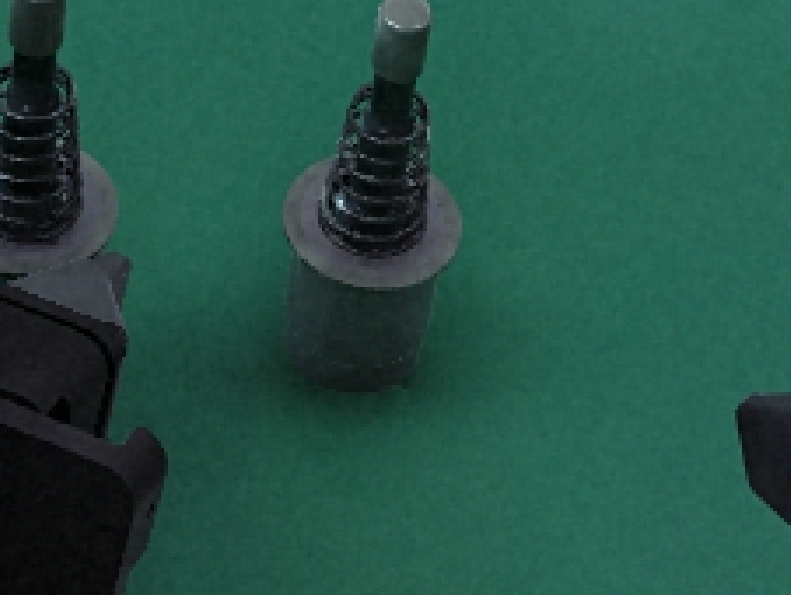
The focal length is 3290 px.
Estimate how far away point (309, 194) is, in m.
0.56
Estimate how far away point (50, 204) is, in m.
0.53
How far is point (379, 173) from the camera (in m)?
0.55
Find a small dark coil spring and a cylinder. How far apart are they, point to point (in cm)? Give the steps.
Small dark coil spring: at (414, 190), depth ≈ 54.8 cm
Cylinder: at (355, 302), depth ≈ 55.7 cm
Difference in the image plane ≈ 2.2 cm
Depth difference = 55.7 - 54.8 = 0.9 cm
Straight-line distance = sqrt(difference in the image plane^2 + depth difference^2) = sqrt(2.2^2 + 0.9^2) = 2.4 cm
